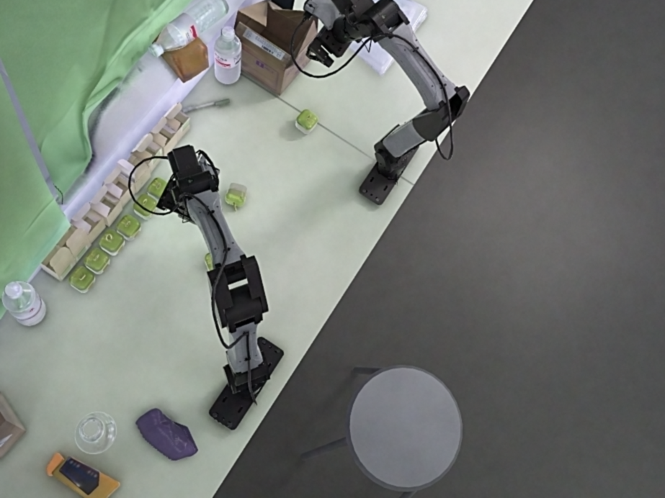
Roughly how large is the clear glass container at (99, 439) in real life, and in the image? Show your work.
True size: about 8.2 cm
Edge pixels: (74, 432), (116, 432)
Size in pixels = 116 - 74 = 42 px
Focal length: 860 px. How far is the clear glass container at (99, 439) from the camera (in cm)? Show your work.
Distance = focal length * true size / size in pixels = 860 * 8.2 / 42 = 167.9 cm
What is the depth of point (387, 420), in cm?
218.8
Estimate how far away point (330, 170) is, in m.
2.137
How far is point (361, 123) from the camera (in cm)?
220.6
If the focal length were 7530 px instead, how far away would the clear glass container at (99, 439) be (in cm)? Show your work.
Distance = focal length * true size / size in pixels = 7530 * 8.2 / 42 = 1470.1 cm
